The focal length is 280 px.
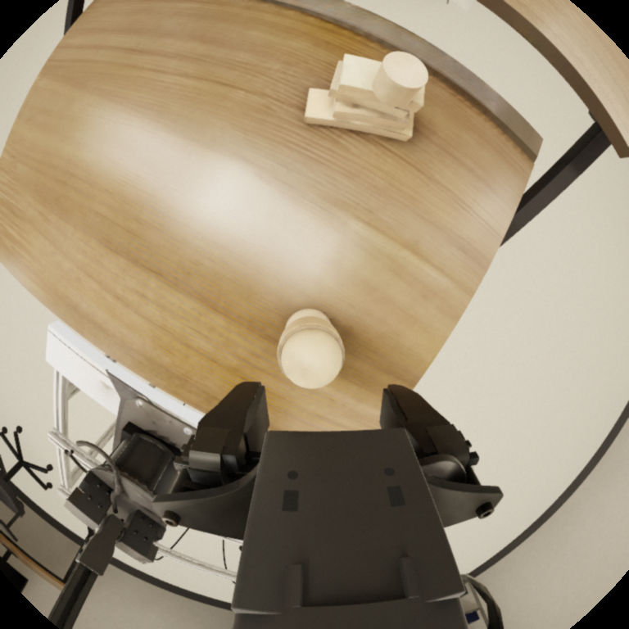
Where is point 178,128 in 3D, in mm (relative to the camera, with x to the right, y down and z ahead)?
(-122, -167, 190)

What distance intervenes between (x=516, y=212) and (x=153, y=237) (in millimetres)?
354

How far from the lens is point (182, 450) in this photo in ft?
0.261

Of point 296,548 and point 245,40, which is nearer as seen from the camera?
point 296,548

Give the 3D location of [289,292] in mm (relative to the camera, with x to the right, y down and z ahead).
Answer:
(-21, -18, 234)

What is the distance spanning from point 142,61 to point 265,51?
13.5 centimetres

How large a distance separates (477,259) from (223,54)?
31.6 centimetres

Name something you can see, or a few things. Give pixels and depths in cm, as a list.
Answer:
- light beige ball (318,357): 16.8 cm
- light wooden block (314,111): 18.3 cm
- light wooden cylinder (395,78): 11.6 cm
- wooden cup (315,322): 18.9 cm

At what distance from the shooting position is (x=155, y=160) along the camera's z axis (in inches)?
7.75

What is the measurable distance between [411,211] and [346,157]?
2.84 inches

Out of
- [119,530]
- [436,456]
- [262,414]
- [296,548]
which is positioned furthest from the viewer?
[119,530]

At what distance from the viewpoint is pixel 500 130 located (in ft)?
0.652

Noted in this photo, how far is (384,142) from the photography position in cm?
20.4

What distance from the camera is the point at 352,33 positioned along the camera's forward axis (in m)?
0.170

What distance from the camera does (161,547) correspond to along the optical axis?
0.384m

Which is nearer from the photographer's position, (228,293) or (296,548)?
(296,548)

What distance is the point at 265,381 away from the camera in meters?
0.255

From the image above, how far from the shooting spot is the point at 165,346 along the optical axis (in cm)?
24.2
